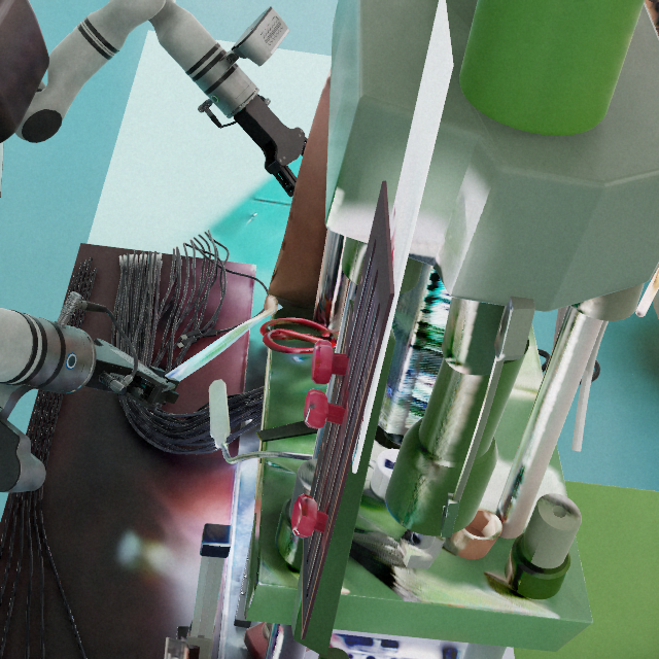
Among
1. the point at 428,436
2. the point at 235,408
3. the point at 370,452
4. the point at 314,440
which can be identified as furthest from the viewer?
the point at 235,408

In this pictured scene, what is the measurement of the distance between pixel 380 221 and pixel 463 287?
0.366 feet

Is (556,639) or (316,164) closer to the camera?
(556,639)

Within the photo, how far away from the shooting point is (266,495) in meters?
1.110

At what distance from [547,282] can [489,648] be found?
16.87 inches

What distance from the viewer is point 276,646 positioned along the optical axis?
1133 mm

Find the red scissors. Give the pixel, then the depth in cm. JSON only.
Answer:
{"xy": [323, 332], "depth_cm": 128.2}

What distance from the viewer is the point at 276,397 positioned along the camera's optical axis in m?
1.209

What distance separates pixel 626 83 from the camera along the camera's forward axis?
2.929 feet

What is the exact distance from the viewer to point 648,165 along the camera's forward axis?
807mm

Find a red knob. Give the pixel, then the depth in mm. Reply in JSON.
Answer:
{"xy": [307, 519], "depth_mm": 829}

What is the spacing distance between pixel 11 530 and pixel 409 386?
510 millimetres

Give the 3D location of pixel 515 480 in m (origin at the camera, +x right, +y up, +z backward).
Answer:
(0.162, -0.132, -1.066)

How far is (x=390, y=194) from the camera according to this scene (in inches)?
33.02

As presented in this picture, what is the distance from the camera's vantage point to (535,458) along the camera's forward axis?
1.042m

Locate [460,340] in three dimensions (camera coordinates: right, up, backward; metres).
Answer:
(0.095, -0.008, -0.879)

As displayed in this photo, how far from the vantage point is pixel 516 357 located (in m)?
0.853

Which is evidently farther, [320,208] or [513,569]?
[320,208]

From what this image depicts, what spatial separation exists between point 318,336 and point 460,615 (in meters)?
0.346
